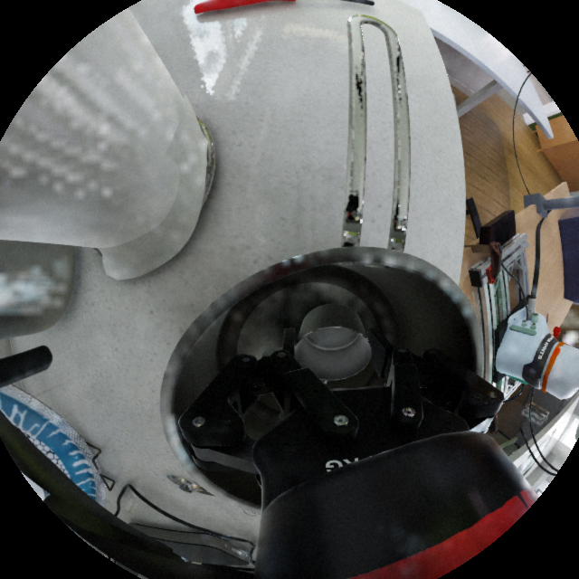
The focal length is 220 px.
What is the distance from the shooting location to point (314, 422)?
2.71 inches

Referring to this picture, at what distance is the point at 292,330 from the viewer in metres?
0.153

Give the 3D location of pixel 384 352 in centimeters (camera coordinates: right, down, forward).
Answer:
(5.8, 3.9, 12.6)

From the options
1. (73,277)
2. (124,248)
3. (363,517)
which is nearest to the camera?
(363,517)

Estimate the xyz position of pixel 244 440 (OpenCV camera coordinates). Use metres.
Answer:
(-0.016, 0.055, 0.068)

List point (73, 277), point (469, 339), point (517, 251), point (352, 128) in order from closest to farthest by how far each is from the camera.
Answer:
point (352, 128) → point (469, 339) → point (73, 277) → point (517, 251)

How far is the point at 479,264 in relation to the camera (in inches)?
14.47

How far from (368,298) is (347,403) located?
0.377ft

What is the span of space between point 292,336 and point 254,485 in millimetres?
109

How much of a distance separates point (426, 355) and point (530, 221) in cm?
77.2

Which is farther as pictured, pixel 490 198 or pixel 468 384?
pixel 490 198

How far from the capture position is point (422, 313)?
0.128m

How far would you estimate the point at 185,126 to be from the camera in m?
0.093

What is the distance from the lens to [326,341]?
178mm

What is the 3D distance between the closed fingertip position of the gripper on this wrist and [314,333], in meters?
0.015

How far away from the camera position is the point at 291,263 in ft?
0.235

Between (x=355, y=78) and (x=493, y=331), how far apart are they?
1.916ft

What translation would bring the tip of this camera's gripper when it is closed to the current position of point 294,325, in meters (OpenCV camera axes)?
(-0.027, -0.008, 0.012)

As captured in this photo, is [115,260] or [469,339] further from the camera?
[115,260]

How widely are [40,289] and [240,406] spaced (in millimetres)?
199

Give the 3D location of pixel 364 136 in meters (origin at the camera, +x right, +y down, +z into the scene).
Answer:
(0.029, -0.060, 0.069)

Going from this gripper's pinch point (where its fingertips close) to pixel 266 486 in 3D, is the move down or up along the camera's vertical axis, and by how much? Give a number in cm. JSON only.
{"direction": "down", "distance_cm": 1.8}

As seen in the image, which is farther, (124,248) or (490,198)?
(490,198)

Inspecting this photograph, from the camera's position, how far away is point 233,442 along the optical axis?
0.063 meters

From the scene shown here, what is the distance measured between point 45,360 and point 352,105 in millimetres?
271

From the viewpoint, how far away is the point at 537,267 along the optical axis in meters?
0.325

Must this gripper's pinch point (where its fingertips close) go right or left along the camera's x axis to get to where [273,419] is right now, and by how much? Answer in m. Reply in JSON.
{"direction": "left", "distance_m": 0.046}
